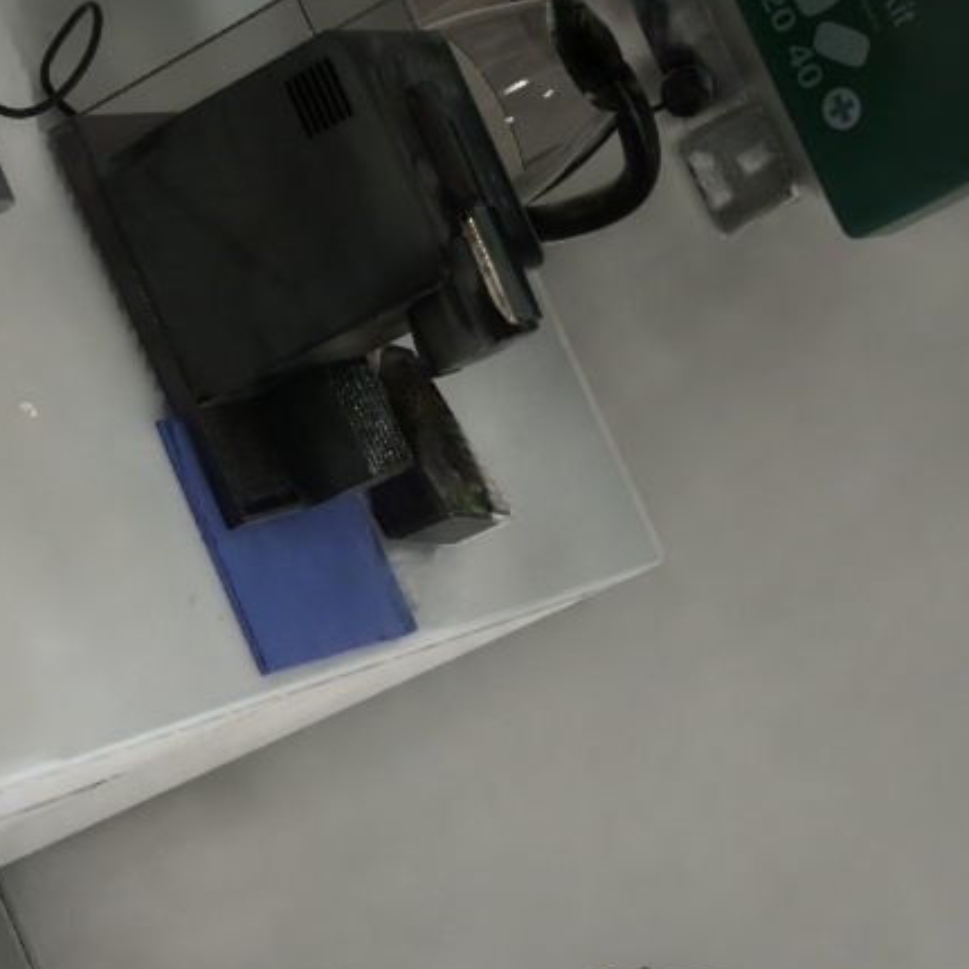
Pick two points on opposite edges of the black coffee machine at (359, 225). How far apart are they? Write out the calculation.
Actual size ≈ 28.7 cm
Edge pixels: (134, 329), (503, 159)
Size in pixels = √((503 − 134)² + (329 − 159)²) = 406 px
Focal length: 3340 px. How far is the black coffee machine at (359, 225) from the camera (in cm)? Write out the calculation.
Depth = focal length × actual size / size in pixels = 3340 × 28.7 / 406 = 236.1 cm
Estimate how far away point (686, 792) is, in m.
2.984
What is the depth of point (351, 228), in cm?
225.1
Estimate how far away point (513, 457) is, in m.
2.795
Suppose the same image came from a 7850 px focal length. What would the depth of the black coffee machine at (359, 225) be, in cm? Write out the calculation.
Depth = focal length × actual size / size in pixels = 7850 × 28.7 / 406 = 554.9 cm
